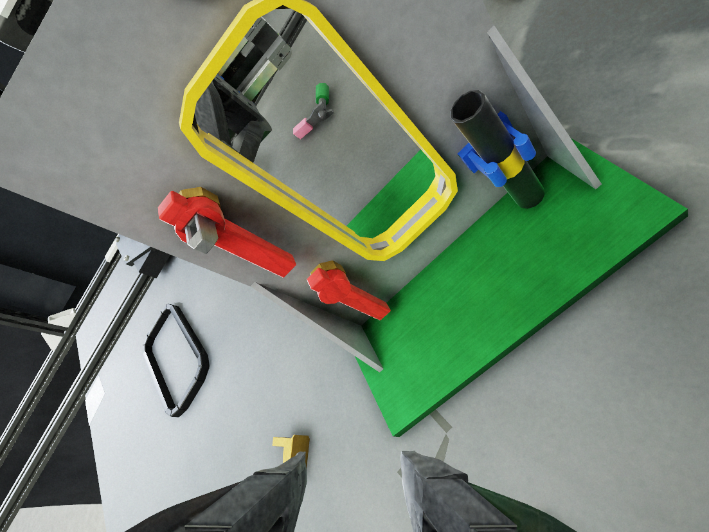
For this image, is the red turning handle @ x=329, y=285 less than 0.4 m away from the camera?
A. No
B. Yes

B

What distance is there between the black tube @ x=481, y=126 and the lever @ x=235, y=237?
A. 0.124 m
B. 0.077 m
C. 0.319 m
D. 0.199 m

A

Is the gasket @ x=186, y=332 less than 0.7 m away from where the picture was taken?
A. No
B. Yes

B

Work out how far the black tube @ x=481, y=126 is from the camera's viewpoint.
A. 0.185 m
B. 0.287 m

A

